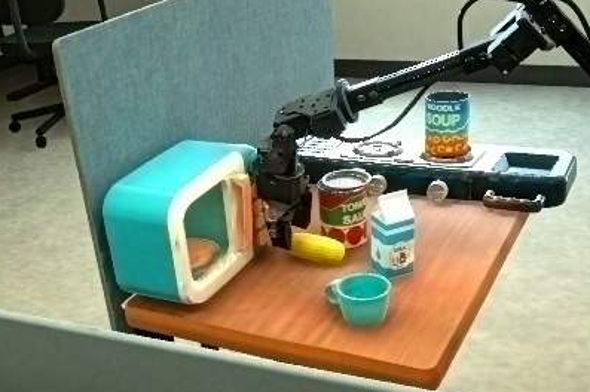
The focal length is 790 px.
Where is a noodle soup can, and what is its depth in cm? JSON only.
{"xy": [446, 140], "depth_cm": 115.1}
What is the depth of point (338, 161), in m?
1.21
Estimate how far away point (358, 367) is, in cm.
83.6
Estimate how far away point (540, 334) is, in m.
2.00
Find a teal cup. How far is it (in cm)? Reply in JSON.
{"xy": [360, 305], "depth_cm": 85.5}
